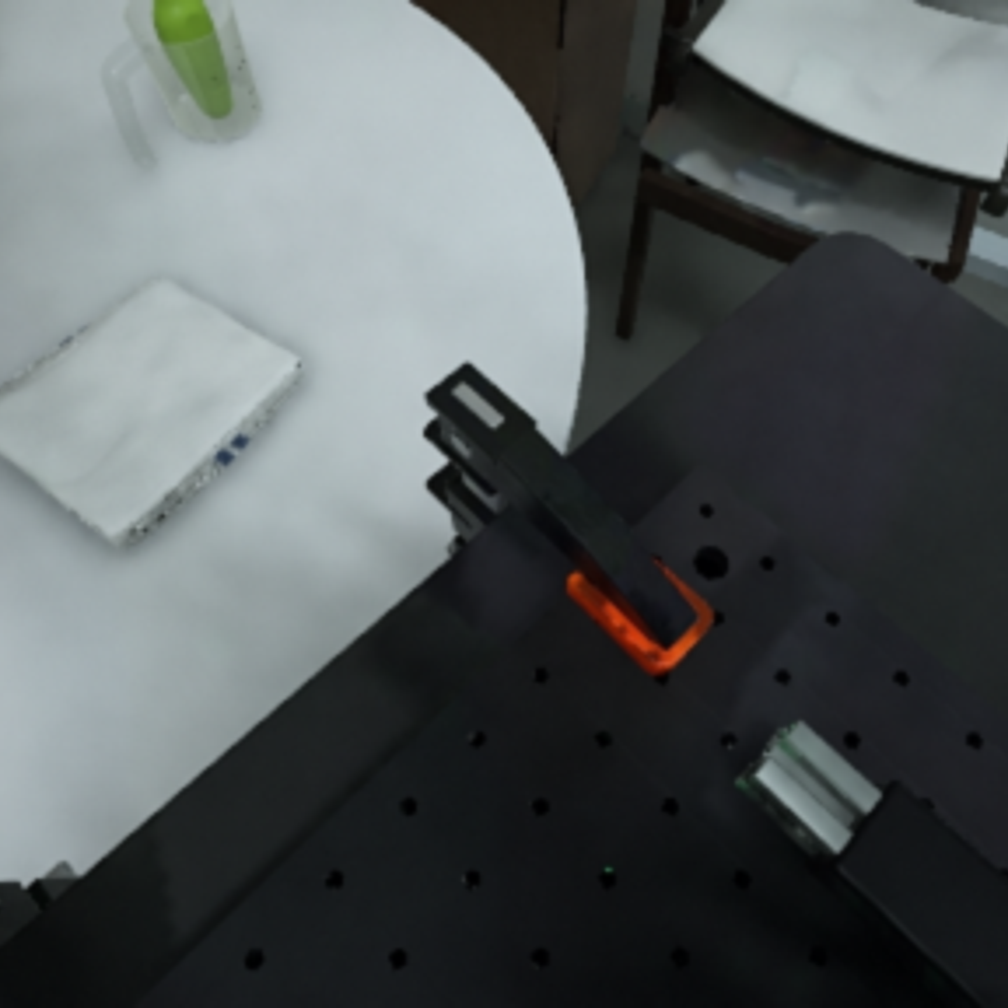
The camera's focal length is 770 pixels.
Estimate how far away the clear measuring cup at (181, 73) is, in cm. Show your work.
Actual size ≈ 10.8 cm
Endpoints: (108, 94), (248, 54)
Size in the image = sqrt((248 - 108)^2 + (94 - 54)^2) = 146 px
Depth = focal length * actual size / size in the image = 770 * 10.8 / 146 = 57.0 cm
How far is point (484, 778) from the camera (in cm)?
21.5
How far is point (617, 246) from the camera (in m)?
1.581
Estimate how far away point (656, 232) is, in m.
1.600
